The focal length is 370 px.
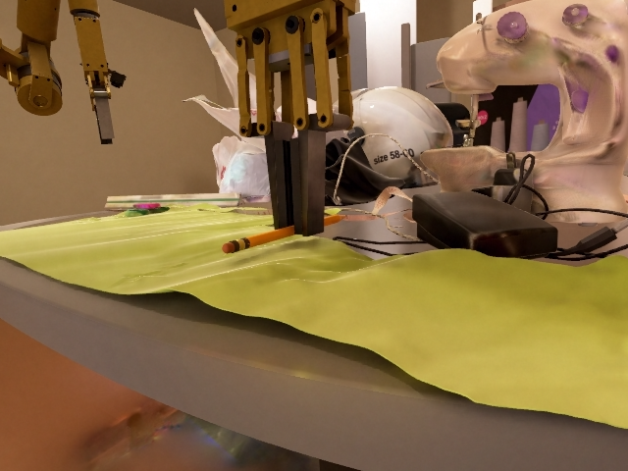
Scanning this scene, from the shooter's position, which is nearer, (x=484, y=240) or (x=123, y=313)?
(x=123, y=313)

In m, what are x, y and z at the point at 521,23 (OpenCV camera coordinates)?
(0.160, -0.164, 0.281)

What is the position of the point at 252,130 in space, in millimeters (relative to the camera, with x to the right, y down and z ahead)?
(-45, -78, 269)

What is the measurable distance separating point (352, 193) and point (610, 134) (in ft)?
1.146

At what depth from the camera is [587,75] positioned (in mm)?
282

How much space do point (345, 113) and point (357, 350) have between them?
0.575 ft

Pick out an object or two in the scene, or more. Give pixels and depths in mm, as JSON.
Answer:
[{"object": "green handled scissors", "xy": [130, 213], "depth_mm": 546}, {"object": "white cable", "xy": [335, 200], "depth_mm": 539}, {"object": "measuring tape", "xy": [381, 200], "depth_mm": 429}]

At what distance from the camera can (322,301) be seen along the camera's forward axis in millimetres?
151

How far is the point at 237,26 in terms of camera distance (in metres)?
0.253

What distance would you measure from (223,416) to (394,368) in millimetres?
63

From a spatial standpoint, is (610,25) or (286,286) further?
(610,25)

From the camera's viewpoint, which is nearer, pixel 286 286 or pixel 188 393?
pixel 188 393

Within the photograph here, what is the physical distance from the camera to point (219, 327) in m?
0.148

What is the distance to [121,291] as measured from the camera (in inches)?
7.39

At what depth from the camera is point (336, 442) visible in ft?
0.357

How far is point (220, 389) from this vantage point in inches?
4.95

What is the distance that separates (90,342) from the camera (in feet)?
0.548

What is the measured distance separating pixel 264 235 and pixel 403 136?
1.914 feet
